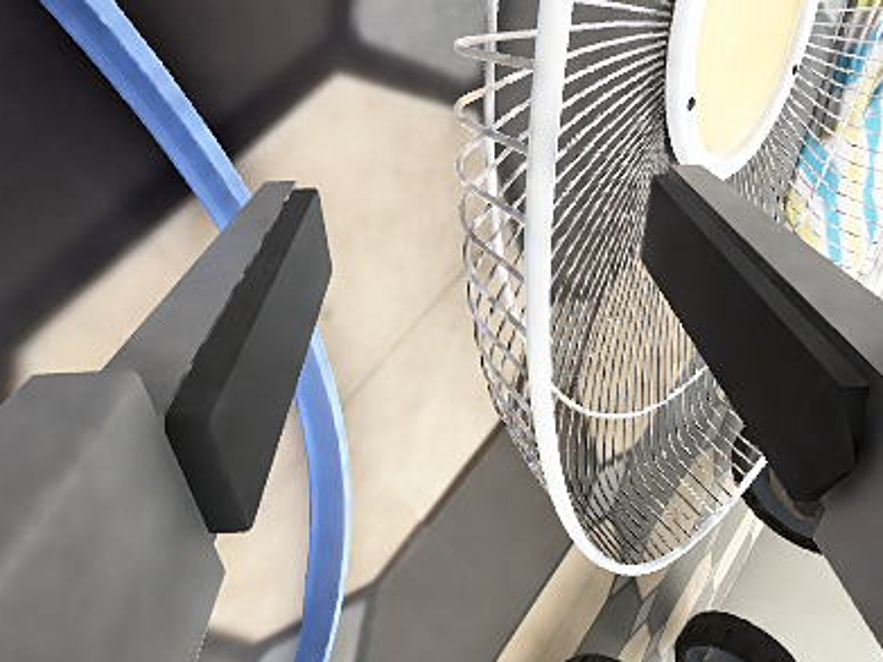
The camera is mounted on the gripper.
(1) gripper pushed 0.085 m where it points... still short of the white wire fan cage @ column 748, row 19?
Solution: Yes.
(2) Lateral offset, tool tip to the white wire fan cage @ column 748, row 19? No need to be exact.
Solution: Right by 0.12 m.
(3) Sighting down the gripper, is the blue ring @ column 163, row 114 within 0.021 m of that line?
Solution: No.
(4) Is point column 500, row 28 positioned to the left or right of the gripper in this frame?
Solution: Right.
